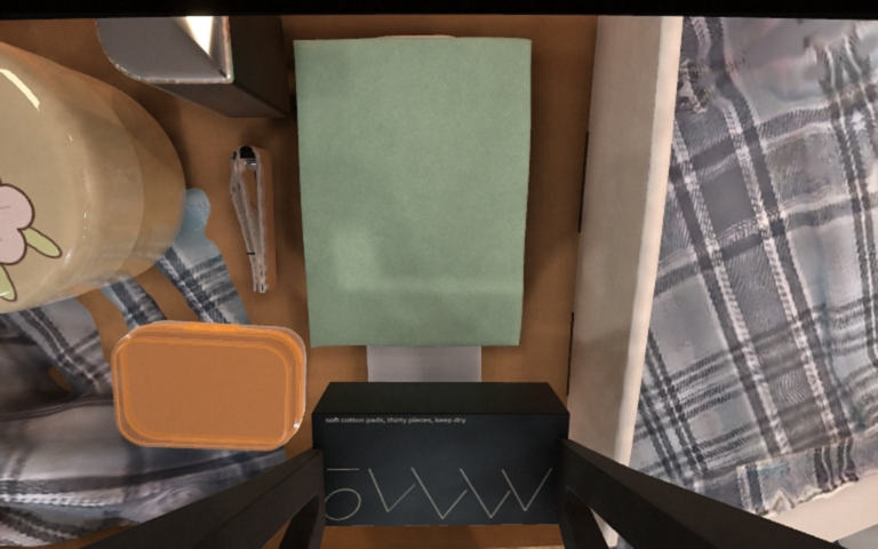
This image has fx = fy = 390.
- the silver nail clipper in-plane fingertip correction: left: 6.2 centimeters; up: 5.4 centimeters
- the green rectangular slab at (455, 192) alignment move from the tool axis: right: 0.5 centimeters; up: 7.6 centimeters
- required lateral move for the orange plastic container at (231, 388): left
- fingertip approach offset of the silver nail clipper: 3.5 centimeters
- shift to point the fingers at the round tin at (157, 177): left: 9.1 centimeters; up: 8.1 centimeters
- wrist image vertical delta from the tool axis to the orange plastic container: up: 1.0 centimeters
- the round tin at (157, 177) forward separation from the gripper tips along the gripper's pointing direction: 2.7 centimeters
